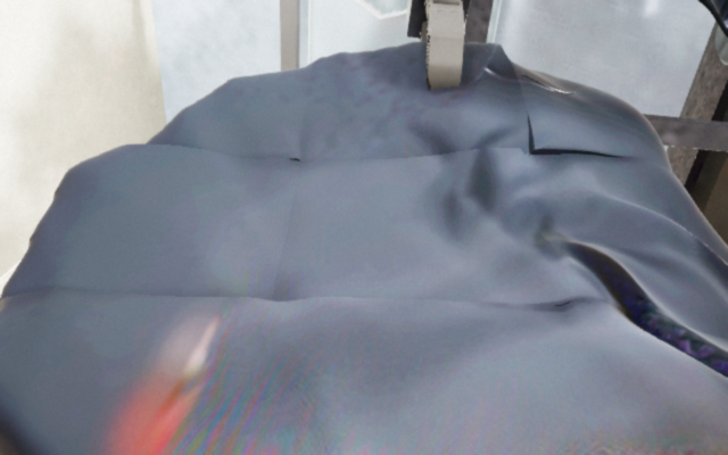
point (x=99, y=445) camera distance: 252 millimeters.
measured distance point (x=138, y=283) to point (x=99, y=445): 96 millimeters.
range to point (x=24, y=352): 276 millimeters.
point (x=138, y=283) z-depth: 320 millimeters.
